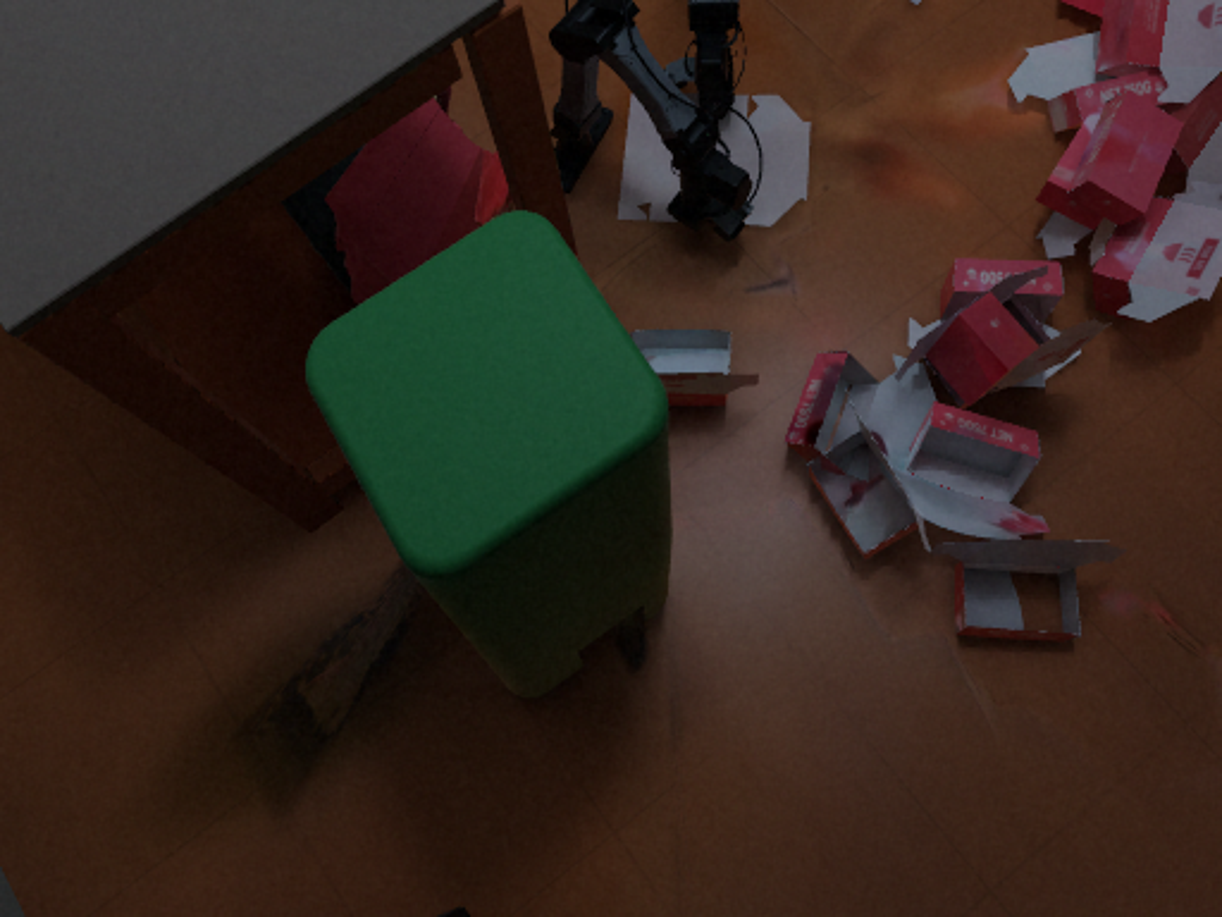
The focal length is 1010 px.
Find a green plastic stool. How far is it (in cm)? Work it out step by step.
Pixel: (500, 526)
Opposite edges: (391, 539), (651, 365)
Span in pixels = sqrt((651 - 391)^2 + (539 - 365)^2) = 313 px
True span ≈ 29.4 cm
Distance = focal length * true span / span in pixels = 1010 * 29.4 / 313 = 94.9 cm
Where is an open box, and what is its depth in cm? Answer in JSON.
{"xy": [979, 564], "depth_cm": 161.5}
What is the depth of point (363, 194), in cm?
156.5
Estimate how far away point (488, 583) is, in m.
1.008
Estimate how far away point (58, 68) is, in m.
1.108
